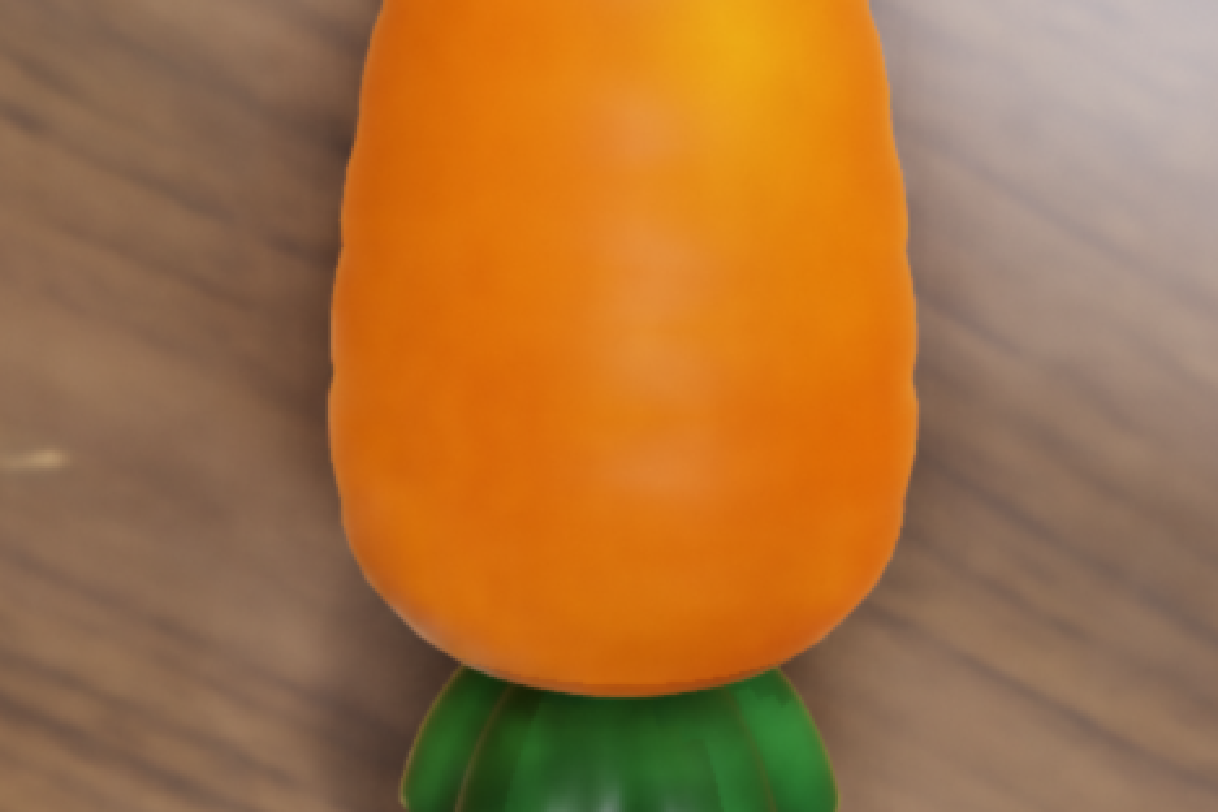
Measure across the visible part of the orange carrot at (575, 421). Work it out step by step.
True size ≈ 3.8 cm
Edge pixels: (328, 421), (916, 421)
Size in the image = 916 − 328 = 588 px
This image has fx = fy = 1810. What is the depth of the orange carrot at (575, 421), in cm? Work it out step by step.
Depth = focal length × true size ÷ size in the image = 1810 × 3.8 ÷ 588 = 11.7 cm
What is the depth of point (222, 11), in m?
0.138
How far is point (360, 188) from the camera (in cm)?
11.3
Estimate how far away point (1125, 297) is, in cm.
14.2
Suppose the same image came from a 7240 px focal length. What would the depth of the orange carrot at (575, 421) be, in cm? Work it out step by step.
Depth = focal length × true size ÷ size in the image = 7240 × 3.8 ÷ 588 = 46.8 cm
